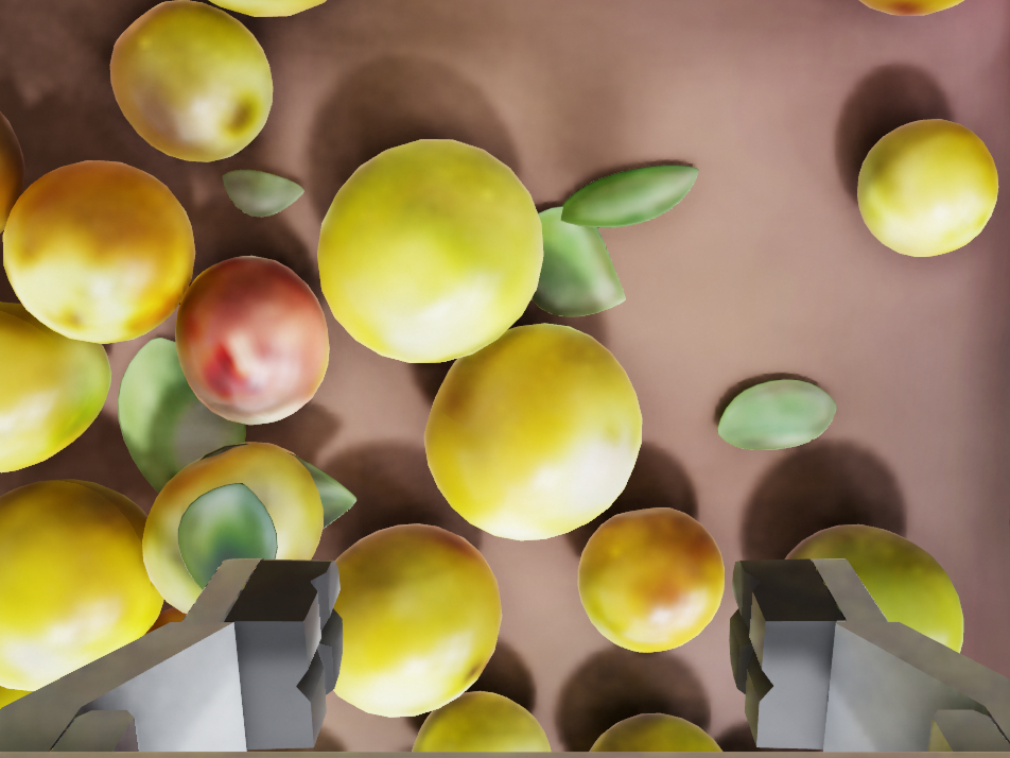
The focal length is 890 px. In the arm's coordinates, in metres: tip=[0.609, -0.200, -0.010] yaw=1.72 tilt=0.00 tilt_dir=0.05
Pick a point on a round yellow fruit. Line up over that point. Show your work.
Round yellow fruit: pixel (519, 401)
Spot straight below the gripper: (537, 479)
Gap right in the picture ≈ -0.004 m
Gap up in the picture ≈ 0.013 m
Picture right, in the arm's axes = (cos(yaw), sin(yaw)) = (cos(1.72), sin(1.72)) = (-0.149, 0.989)
Picture up, in the arm's axes = (-sin(yaw), cos(yaw)) = (-0.989, -0.149)
Move = gap right × picture right + gap up × picture up = -0.004 × (-0.149, 0.989) + 0.013 × (-0.989, -0.149) = (-0.012, -0.006) m
Target = tip + move = (0.609, -0.200) + (-0.012, -0.006) = (0.597, -0.206) m
Length of the move = √((-0.012)² + (-0.006)²) = 0.013 m
Lined up already (within 0.02 m)? 0.013 < 0.02, so yes
